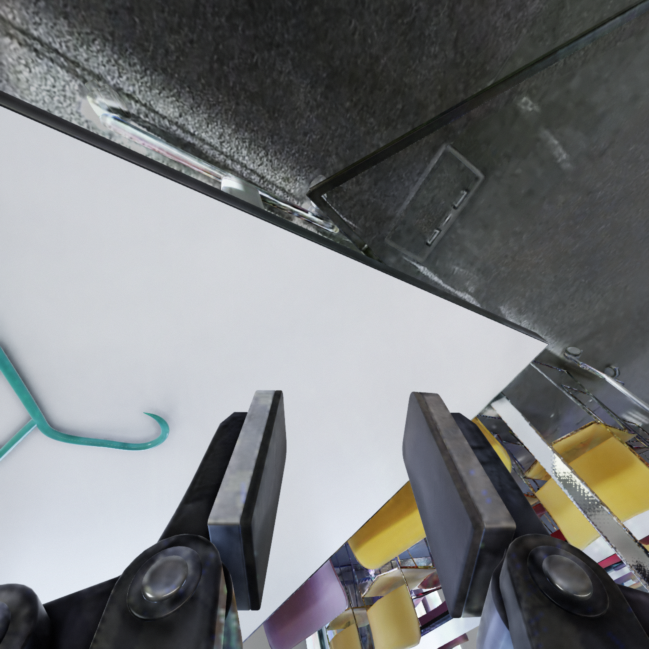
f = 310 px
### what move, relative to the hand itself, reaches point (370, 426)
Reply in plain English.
About 0.059 metres to the right, 0.239 metres down and 0.286 metres forward.

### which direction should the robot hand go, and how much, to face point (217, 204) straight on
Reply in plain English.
Adjust 0.081 metres to the left and 0.051 metres up.

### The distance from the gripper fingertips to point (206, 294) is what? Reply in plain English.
My estimate: 0.212 metres.

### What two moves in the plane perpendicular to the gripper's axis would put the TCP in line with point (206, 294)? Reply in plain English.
The alignment correction needed for point (206, 294) in the gripper's own frame is 0.104 metres to the left and 0.019 metres down.

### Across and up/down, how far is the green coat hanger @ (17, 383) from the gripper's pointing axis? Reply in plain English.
To line the gripper up with the green coat hanger @ (17, 383) in its own frame, it should move 0.257 metres to the left and 0.087 metres down.

